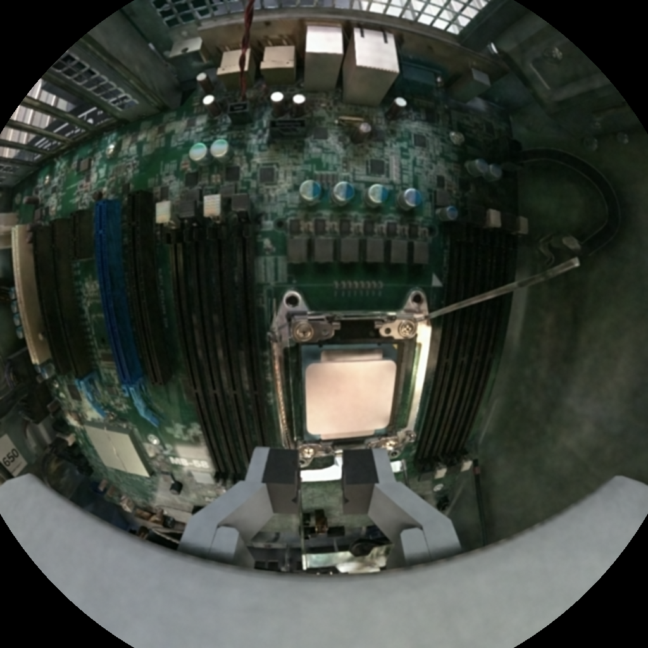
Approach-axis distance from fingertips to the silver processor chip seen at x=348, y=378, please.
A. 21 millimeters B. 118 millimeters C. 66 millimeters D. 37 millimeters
D.
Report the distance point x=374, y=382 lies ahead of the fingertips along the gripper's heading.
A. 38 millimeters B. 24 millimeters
A.
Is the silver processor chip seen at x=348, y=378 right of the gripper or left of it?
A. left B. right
B.
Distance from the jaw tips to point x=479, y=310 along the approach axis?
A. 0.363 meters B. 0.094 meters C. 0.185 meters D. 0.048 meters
D.
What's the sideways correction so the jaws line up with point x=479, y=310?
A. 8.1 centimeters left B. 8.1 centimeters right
B.
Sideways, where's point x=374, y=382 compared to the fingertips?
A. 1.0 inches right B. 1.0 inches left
A.
